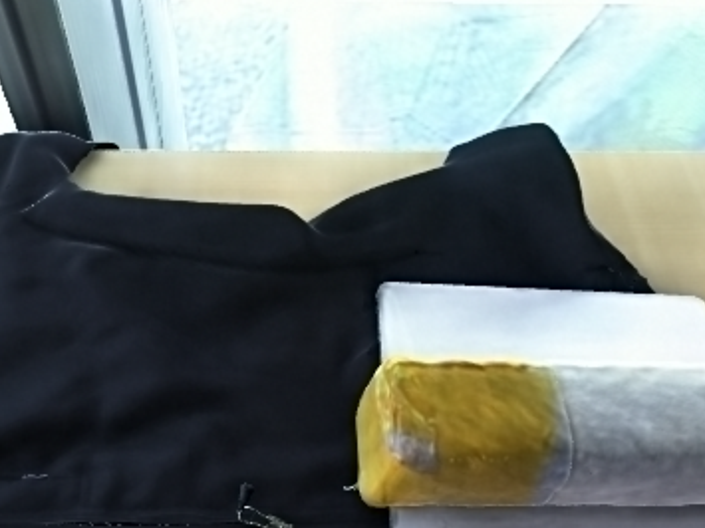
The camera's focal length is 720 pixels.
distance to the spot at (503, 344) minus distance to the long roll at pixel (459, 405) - 4 inches
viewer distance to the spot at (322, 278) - 17 inches
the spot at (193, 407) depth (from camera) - 15 inches
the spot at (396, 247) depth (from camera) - 18 inches
